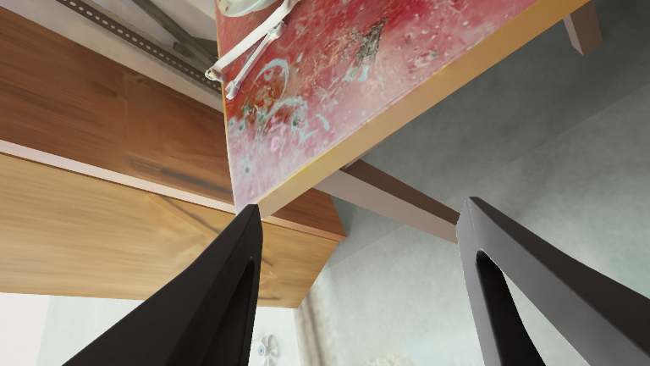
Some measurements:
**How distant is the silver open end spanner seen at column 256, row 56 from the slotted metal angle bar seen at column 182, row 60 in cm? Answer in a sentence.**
The direct distance between the slotted metal angle bar seen at column 182, row 60 and the silver open end spanner seen at column 256, row 56 works out to 83.6 cm.

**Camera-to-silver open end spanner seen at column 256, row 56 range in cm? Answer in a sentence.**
The depth at the silver open end spanner seen at column 256, row 56 is 51.0 cm.

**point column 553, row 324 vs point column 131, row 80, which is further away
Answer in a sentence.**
Measured from the camera, the farther of point column 553, row 324 and point column 131, row 80 is point column 131, row 80.

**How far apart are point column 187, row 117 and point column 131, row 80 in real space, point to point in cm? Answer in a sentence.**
The segment joining point column 187, row 117 and point column 131, row 80 has a length of 17.7 cm.

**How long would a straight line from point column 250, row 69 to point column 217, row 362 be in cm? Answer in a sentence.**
The segment joining point column 250, row 69 and point column 217, row 362 has a length of 49.0 cm.

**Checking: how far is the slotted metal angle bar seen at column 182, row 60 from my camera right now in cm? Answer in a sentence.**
The camera sees the slotted metal angle bar seen at column 182, row 60 at a depth of 121.1 cm.

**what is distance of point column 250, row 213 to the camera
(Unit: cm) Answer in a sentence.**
The distance between the lens and point column 250, row 213 is 9.4 cm.

